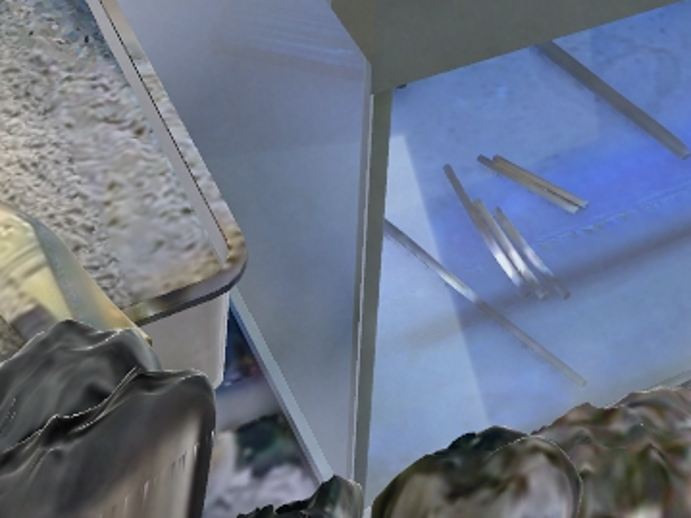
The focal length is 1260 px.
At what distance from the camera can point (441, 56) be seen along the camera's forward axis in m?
0.262

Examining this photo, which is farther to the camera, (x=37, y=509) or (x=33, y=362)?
(x=33, y=362)

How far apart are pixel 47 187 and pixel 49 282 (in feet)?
0.194

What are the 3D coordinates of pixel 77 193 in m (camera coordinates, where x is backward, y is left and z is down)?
(-0.414, 0.086, -0.021)

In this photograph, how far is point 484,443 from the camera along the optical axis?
37.2cm

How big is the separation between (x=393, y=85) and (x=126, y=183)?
0.175 m

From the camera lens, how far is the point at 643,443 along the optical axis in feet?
1.270

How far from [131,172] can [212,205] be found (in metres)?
0.037

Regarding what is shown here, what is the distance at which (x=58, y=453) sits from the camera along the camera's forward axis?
29.0 centimetres

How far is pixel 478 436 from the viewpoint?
0.376m

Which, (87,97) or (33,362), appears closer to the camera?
(33,362)

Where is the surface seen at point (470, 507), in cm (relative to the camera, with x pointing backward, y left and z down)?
(-35.6, -3.5, 7.0)

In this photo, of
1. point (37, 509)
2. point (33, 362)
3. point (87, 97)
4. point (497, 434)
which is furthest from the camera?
point (87, 97)

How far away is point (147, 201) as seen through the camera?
413mm

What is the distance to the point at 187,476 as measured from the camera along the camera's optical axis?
28.9 cm

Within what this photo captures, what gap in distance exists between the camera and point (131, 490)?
285 mm

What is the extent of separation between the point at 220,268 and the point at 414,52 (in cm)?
15.4
